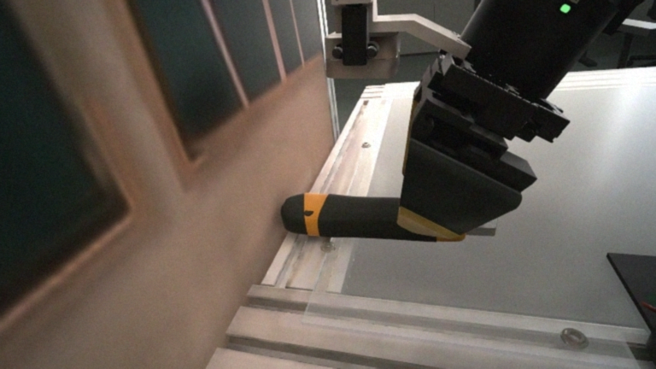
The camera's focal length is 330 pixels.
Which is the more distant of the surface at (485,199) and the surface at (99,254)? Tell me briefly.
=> The surface at (485,199), it's more distant.
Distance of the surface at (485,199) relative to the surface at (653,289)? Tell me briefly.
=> 124 mm
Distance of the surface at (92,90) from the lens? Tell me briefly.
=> Close to 121 mm.
